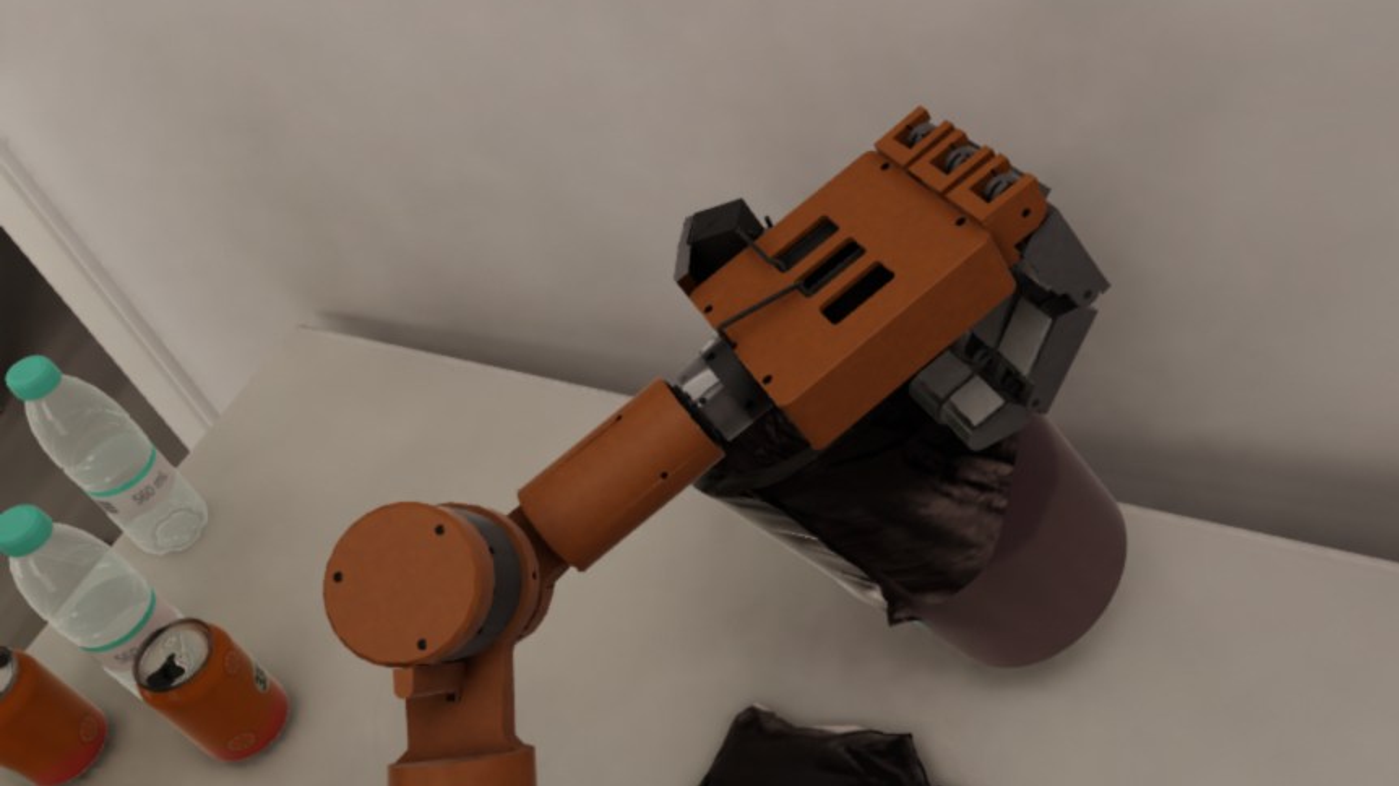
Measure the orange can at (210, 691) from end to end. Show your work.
Actual span ≈ 12.0 cm
Edges: (152, 633), (265, 746)
Apparent span = sqrt((265 - 152)^2 + (746 - 633)^2) = 160 px
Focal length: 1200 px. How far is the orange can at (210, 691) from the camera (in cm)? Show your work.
Depth = focal length * actual span / apparent span = 1200 * 12.0 / 160 = 90.0 cm
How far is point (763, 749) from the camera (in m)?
0.850
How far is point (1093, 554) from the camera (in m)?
0.802
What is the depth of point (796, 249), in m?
0.612
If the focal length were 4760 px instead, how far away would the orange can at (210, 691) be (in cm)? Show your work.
Depth = focal length * actual span / apparent span = 4760 * 12.0 / 160 = 357.0 cm
